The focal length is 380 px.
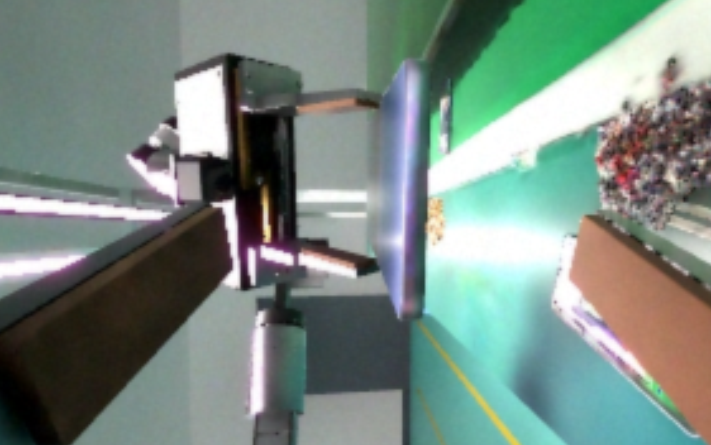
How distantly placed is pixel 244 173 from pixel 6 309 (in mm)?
195

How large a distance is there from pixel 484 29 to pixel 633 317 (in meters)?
0.692

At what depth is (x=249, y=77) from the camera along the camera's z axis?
0.724 ft

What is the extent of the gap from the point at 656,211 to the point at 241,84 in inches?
10.78

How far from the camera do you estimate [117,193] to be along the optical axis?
150.3 centimetres

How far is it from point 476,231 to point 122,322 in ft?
1.902

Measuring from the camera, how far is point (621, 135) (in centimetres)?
26.4

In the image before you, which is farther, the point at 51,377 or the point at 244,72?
the point at 244,72

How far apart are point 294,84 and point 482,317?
1.499 ft

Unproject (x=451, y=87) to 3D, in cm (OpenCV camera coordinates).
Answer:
(21.4, -28.3, 80.5)

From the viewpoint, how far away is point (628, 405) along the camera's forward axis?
0.254m

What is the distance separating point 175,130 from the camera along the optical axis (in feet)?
1.293

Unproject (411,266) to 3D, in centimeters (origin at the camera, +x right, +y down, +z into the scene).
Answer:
(1.8, 1.4, 11.1)

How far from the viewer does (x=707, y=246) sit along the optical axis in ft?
0.655

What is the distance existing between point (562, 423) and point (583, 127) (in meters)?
0.281

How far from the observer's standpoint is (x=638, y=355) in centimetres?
5.2

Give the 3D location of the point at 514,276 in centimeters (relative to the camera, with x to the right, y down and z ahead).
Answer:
(20.3, 7.0, 44.8)

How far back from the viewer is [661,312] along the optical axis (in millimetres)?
48

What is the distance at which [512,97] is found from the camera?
1.706 ft
